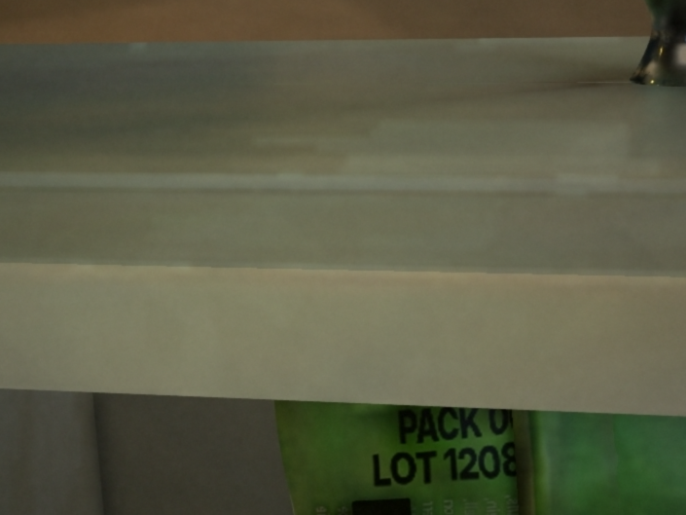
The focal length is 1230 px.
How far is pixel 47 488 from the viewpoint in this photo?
0.742 ft

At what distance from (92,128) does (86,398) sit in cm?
11.3

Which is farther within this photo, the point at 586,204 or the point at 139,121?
the point at 139,121

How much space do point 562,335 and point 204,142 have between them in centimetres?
4.8

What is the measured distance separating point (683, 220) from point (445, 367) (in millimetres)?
23

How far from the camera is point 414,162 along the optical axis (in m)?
0.115

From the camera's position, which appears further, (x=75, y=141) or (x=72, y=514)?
(x=72, y=514)

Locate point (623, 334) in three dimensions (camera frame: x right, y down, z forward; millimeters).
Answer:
(22, 6, 96)

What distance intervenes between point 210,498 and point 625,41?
0.119m

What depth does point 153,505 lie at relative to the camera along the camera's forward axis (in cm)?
25.0

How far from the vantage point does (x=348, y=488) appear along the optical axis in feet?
0.488

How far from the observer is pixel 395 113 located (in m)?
0.143

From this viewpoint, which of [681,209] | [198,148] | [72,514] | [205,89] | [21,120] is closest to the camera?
[681,209]

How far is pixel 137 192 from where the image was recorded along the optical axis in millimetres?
112

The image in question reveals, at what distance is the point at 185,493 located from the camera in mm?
247

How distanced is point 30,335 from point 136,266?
1.2 cm

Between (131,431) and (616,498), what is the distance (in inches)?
4.84

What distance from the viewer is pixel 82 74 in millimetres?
191

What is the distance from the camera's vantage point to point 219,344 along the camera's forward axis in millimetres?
103

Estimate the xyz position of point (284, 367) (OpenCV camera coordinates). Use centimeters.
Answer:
(-0.5, 0.9, 10.2)

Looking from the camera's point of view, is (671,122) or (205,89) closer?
(671,122)

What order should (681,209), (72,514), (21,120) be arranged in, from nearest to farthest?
1. (681,209)
2. (21,120)
3. (72,514)

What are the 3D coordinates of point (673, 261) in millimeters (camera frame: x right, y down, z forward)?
(26, 0, 95)
